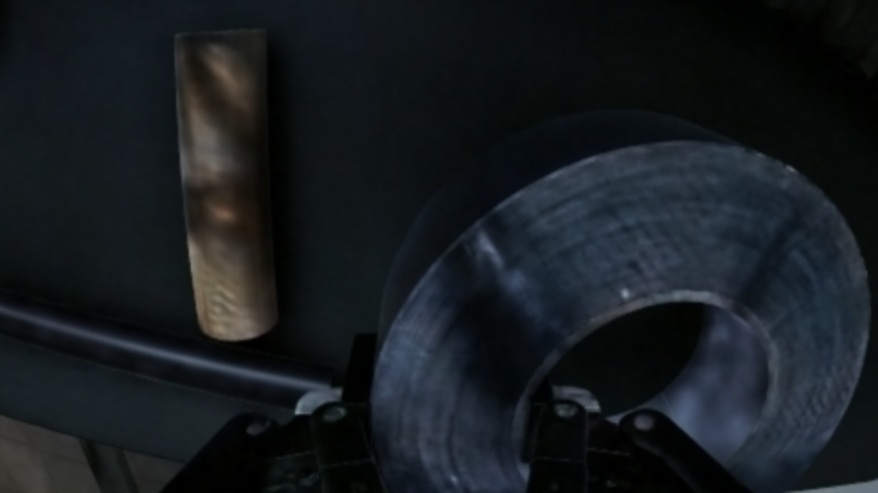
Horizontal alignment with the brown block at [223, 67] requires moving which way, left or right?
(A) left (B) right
A
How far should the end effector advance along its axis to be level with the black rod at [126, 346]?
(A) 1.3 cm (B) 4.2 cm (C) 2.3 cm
B
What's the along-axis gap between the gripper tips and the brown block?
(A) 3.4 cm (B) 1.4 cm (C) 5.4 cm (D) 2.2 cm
A
